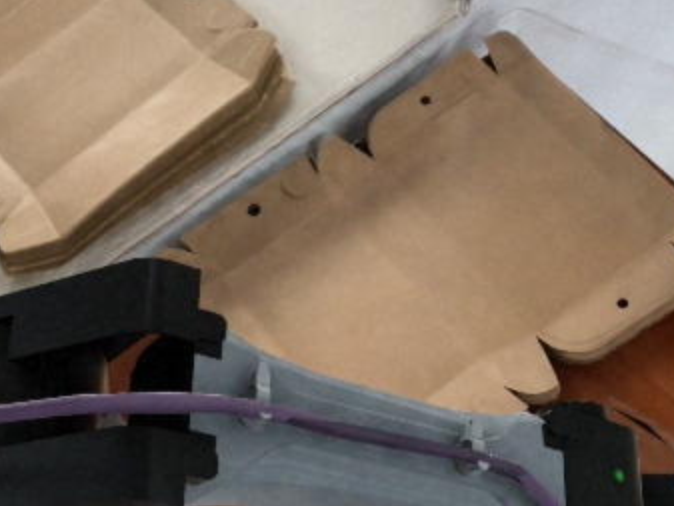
the depth at the spot at pixel (441, 493)? (in centimeters) Answer: 45.4 cm
checking depth order, the spot at pixel (593, 11) or the spot at pixel (491, 351) nearer the camera? Answer: The spot at pixel (491, 351)
Relative to the camera, is the spot at pixel (617, 125) farther off than the spot at pixel (541, 287)? Return a boolean. Answer: True
For the brown cardboard box sheet located at (545, 197) and the spot at pixel (231, 499), which is farther from the camera? Answer: The brown cardboard box sheet located at (545, 197)
For this image, determine the depth of the spot at pixel (445, 259). (in centimeters) Answer: 89.5 cm
